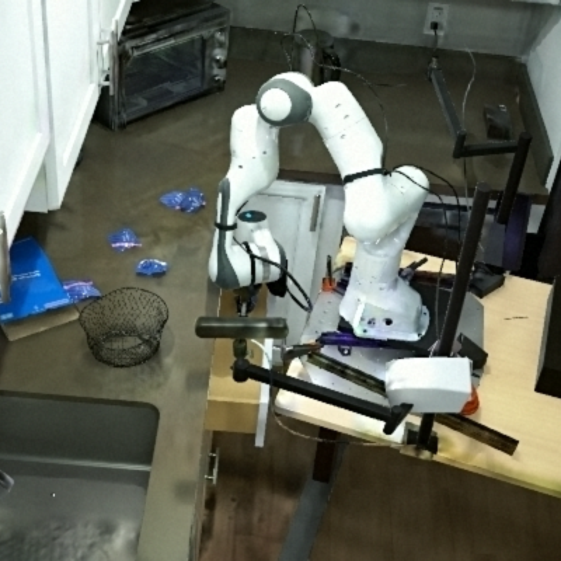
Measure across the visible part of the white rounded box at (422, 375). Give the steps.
Physical size ≈ 16.8 cm
Endpoints: (385, 375), (471, 375)
Apparent size = 471 - 385 = 86 px
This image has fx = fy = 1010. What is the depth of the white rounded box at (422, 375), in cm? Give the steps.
Depth = focal length × physical size / apparent size = 1010 × 16.8 / 86 = 197.3 cm
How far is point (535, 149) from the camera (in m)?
3.112
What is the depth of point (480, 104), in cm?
334.4
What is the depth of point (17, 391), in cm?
217.3
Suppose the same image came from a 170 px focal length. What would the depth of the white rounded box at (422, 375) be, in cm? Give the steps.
Depth = focal length × physical size / apparent size = 170 × 16.8 / 86 = 33.2 cm
